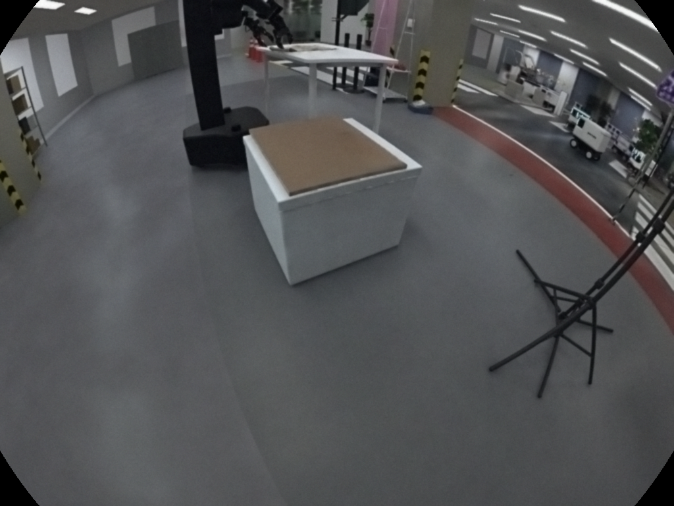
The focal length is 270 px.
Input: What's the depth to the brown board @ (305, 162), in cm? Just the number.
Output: 93.7
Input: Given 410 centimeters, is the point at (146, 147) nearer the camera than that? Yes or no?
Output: yes
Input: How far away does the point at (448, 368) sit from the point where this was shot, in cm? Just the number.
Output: 92.2
